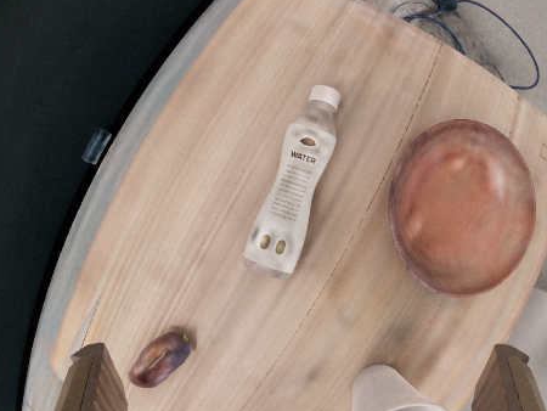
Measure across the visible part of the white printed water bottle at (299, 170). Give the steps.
Actual size ~ 19.4 cm
Edge pixels: (264, 274), (322, 102)
Apparent size = sqrt((322 - 264)**2 + (274 - 102)**2) = 182 px
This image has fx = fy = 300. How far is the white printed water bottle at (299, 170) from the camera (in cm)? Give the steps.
Depth = focal length * actual size / apparent size = 300 * 19.4 / 182 = 32.0 cm
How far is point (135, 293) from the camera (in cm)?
33.4
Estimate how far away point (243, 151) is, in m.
0.36
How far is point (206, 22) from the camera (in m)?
0.43
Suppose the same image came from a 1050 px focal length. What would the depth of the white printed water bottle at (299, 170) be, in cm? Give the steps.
Depth = focal length * actual size / apparent size = 1050 * 19.4 / 182 = 111.9 cm
